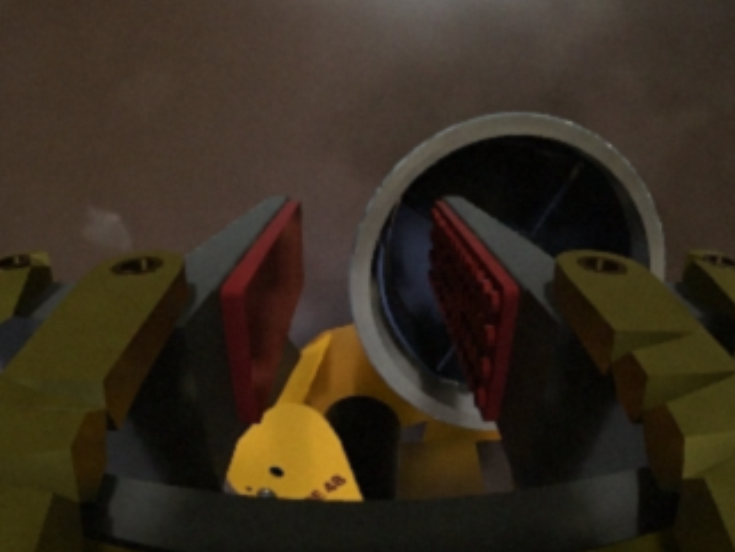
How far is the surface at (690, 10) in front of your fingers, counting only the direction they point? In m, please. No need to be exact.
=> approximately 0.09 meters
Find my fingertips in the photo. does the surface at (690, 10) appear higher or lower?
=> higher
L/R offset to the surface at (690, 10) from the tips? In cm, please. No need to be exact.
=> right: 17 centimeters
